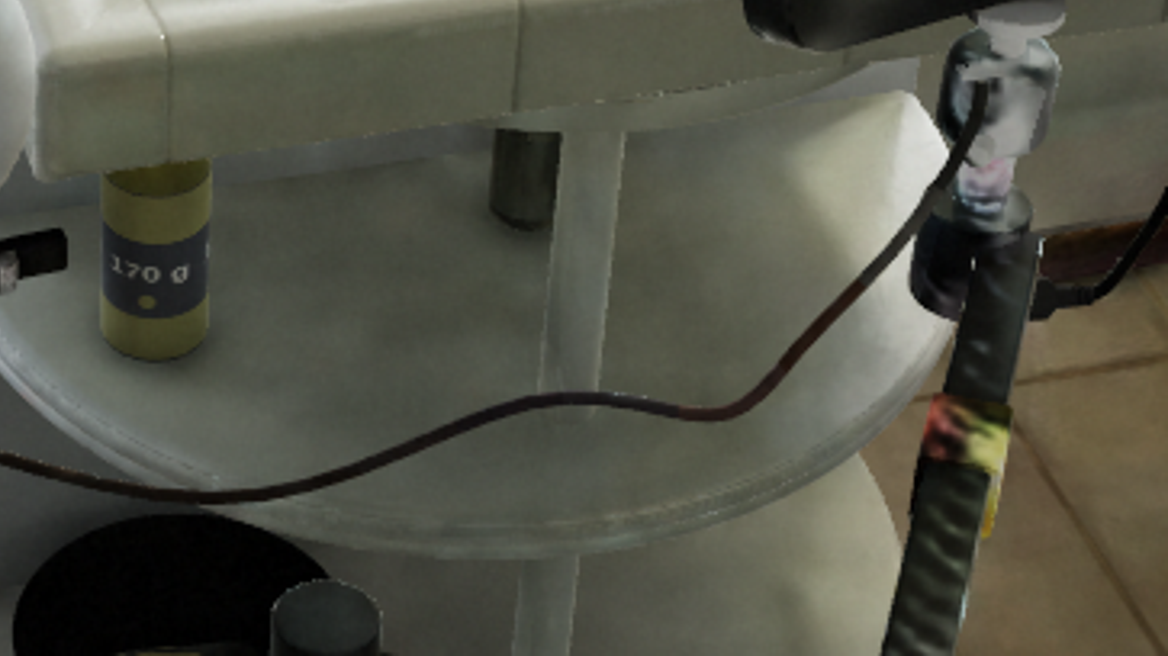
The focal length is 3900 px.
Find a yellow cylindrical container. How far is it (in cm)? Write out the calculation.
Location: (165, 246)
Edges: (100, 263), (209, 263)
Size in the image = 209 − 100 = 109 px
Physical size ≈ 5.4 cm
Depth = focal length × physical size / size in the image = 3900 × 5.4 / 109 = 193.2 cm
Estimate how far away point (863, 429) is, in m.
1.95
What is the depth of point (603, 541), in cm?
188.2
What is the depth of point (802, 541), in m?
2.26
